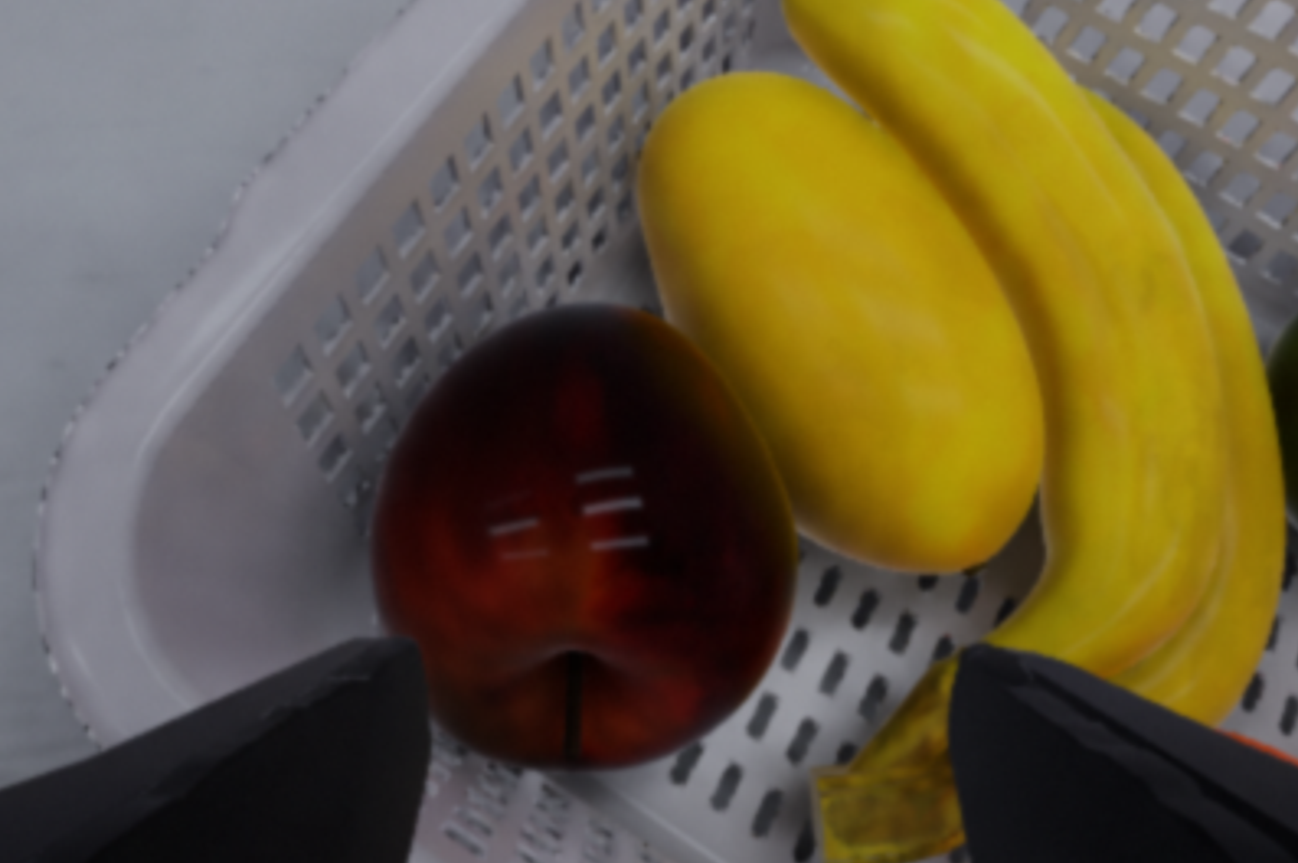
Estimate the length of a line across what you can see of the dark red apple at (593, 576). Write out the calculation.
True size ≈ 7.9 cm
Opposite edges: (470, 347), (686, 748)
Size in the image = sqrt((686 - 470)^2 + (748 - 347)^2) = 455 px
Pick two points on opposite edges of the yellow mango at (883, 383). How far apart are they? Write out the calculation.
True size ≈ 11.2 cm
Opposite edges: (699, 85), (990, 555)
Size in the image = sqrt((990 - 699)^2 + (555 - 85)^2) = 553 px
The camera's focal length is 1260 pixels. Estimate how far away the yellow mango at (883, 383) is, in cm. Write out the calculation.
Distance from the camera = focal length * true size / size in the image = 1260 * 11.2 / 553 = 25.5 cm
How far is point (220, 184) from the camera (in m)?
0.306
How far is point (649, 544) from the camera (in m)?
0.197
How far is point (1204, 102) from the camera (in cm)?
37.7
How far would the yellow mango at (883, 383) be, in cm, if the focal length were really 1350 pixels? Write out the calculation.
Distance from the camera = focal length * true size / size in the image = 1350 * 11.2 / 553 = 27.3 cm
